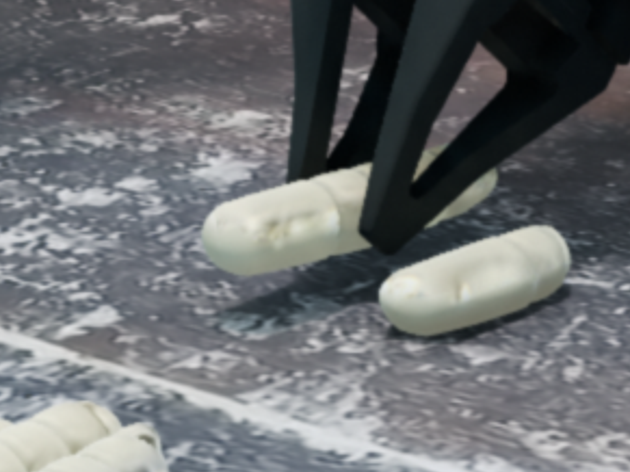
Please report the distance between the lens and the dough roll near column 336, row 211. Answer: Approx. 4.4 feet
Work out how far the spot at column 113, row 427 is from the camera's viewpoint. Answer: Approx. 4.0 feet
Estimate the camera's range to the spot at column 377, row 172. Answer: Approx. 4.4 feet
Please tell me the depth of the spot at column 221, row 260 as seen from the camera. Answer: Approx. 4.3 feet
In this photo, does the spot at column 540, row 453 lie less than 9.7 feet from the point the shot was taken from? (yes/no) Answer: Yes
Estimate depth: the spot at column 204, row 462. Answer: Approx. 4.1 feet
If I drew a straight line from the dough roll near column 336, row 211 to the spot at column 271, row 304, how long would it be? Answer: Approx. 0.1 feet
